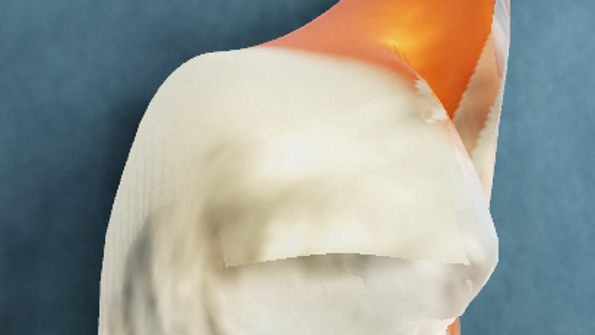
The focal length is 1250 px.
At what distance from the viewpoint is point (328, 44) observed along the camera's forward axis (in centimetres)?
16.0

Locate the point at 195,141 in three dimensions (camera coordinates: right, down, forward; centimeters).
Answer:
(-1.1, -0.3, 13.7)

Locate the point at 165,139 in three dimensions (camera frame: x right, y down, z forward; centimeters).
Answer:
(-1.5, -0.3, 14.5)

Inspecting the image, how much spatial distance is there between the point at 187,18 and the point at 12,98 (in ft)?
0.092

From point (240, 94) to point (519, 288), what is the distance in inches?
3.55

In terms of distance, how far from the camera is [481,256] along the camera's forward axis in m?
0.115

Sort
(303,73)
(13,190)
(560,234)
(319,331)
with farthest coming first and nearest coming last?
(560,234) > (13,190) > (303,73) > (319,331)

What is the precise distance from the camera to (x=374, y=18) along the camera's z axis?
0.543 feet

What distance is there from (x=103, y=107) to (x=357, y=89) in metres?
0.051

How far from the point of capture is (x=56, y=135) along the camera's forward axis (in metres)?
0.174

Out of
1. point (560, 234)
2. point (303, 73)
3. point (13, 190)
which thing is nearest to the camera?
point (303, 73)

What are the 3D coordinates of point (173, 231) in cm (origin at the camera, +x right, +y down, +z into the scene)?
(-1.3, 0.7, 13.3)

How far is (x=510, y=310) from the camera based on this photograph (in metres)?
0.215

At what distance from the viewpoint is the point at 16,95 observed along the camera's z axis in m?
0.171

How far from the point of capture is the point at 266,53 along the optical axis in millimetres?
162

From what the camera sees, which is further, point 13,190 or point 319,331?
point 13,190

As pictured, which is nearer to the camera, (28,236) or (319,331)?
(319,331)

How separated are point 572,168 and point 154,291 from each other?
0.103 metres

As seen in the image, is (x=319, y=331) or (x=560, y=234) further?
(x=560, y=234)

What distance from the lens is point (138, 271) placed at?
0.467 feet

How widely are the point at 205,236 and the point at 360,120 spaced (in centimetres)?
2.1

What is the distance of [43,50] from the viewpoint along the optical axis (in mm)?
172

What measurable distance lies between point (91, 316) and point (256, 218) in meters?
0.066
